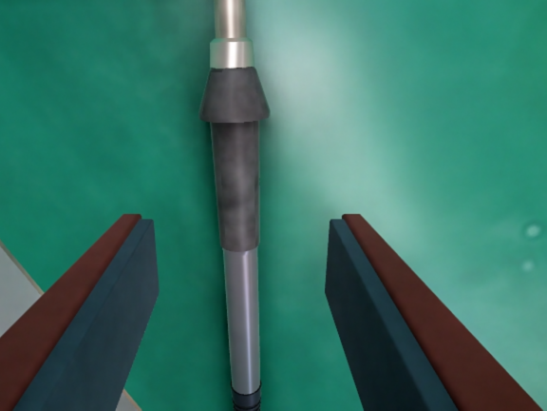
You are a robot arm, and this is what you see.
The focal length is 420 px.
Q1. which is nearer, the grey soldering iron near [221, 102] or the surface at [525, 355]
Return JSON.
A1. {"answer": "grey soldering iron near [221, 102]"}

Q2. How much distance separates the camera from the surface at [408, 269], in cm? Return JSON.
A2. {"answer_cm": 7.1}

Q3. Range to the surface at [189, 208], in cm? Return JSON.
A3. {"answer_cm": 14.1}

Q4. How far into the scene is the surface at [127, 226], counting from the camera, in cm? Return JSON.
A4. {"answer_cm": 8.6}

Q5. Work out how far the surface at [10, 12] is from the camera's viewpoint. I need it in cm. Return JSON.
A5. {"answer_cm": 11.8}

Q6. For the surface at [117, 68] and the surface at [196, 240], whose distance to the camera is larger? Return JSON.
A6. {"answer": "surface at [196, 240]"}

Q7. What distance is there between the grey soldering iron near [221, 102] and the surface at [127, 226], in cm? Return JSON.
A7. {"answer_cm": 4.5}

